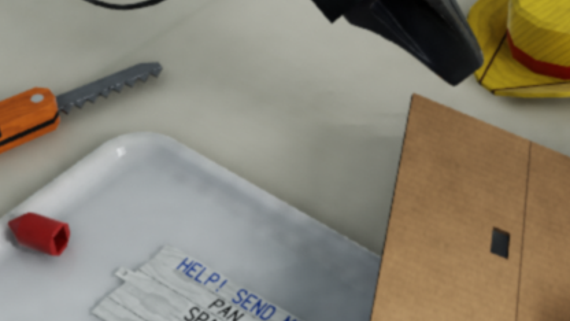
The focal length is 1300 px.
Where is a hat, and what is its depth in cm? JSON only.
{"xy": [563, 45], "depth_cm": 79.4}
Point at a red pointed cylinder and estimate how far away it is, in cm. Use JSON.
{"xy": [52, 235], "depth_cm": 71.4}
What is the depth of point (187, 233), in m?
0.73
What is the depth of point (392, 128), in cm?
79.3
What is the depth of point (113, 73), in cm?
85.1
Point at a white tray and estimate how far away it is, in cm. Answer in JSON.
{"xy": [137, 203], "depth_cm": 75.4}
